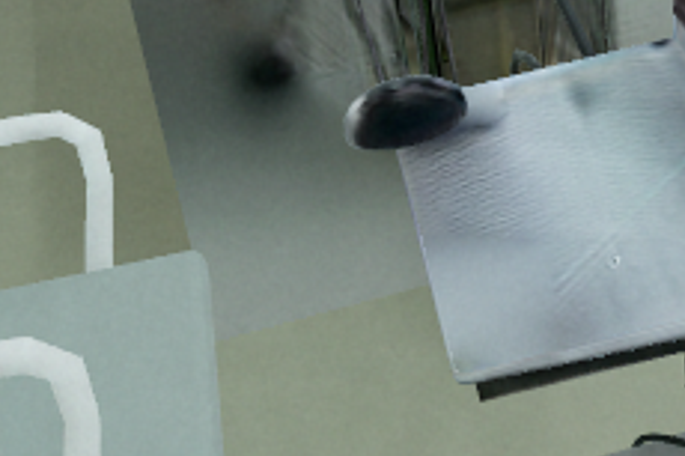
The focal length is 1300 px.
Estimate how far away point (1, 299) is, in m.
1.657
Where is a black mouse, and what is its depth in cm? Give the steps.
Pixel: (436, 108)
Endpoints: (345, 123), (466, 99)
Apparent size = √((466 − 345)² + (123 − 99)²) = 123 px
Physical size ≈ 9.5 cm
Depth = focal length × physical size ÷ apparent size = 1300 × 9.5 ÷ 123 = 100.4 cm
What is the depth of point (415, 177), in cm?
93.9
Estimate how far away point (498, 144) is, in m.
0.953
